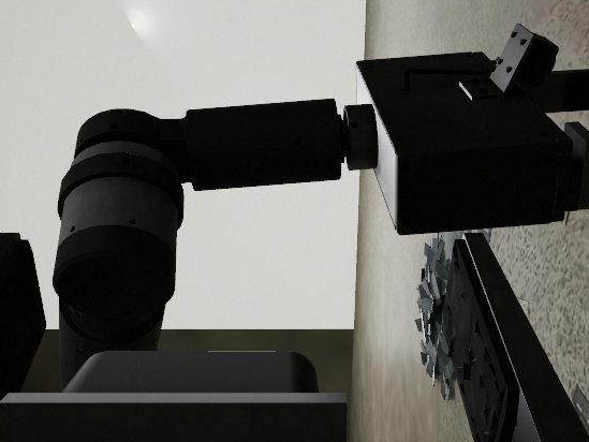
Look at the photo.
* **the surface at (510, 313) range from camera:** 13.4 cm.
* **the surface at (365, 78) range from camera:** 45.3 cm.
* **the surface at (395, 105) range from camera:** 40.8 cm.
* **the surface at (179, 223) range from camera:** 41.0 cm.
